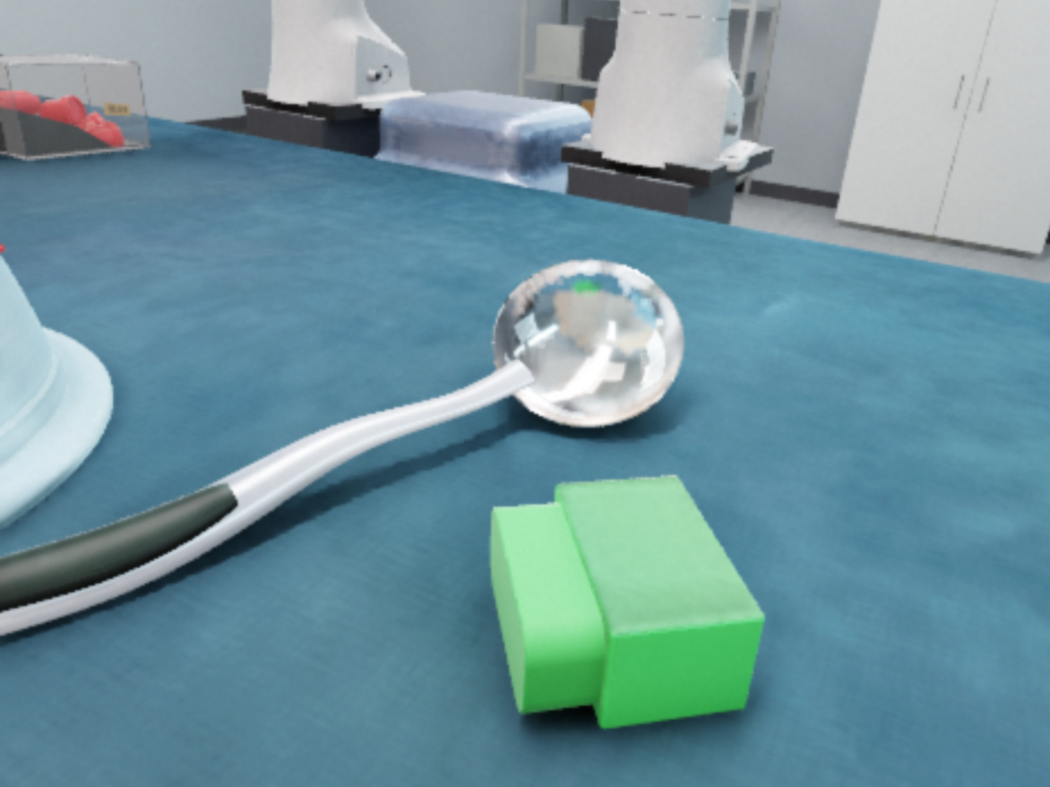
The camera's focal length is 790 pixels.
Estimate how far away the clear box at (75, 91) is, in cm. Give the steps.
Real size ≈ 9.3 cm
Edge pixels: (75, 54), (75, 155)
Size in the image = 155 - 54 = 101 px
Distance = focal length * real size / size in the image = 790 * 9.3 / 101 = 72.7 cm
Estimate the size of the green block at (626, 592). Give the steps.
Real size ≈ 6.6 cm
Edge pixels: (610, 479), (646, 723)
Size in the image = sqrt((646 - 610)^2 + (723 - 479)^2) = 247 px
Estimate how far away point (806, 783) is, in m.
0.18
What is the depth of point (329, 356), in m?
0.36
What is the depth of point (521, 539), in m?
0.20
